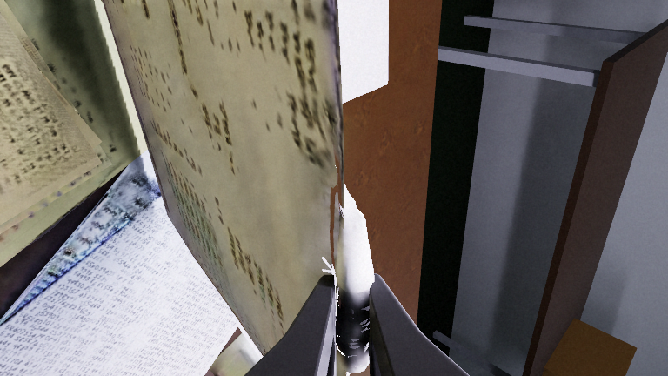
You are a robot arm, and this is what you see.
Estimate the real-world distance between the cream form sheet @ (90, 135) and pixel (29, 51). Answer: 6 centimetres.
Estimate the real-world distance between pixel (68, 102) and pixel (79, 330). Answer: 17 centimetres.
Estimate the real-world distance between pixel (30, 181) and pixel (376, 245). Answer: 43 centimetres.
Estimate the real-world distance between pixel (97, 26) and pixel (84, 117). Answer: 6 centimetres.
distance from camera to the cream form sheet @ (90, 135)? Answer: 30 centimetres.
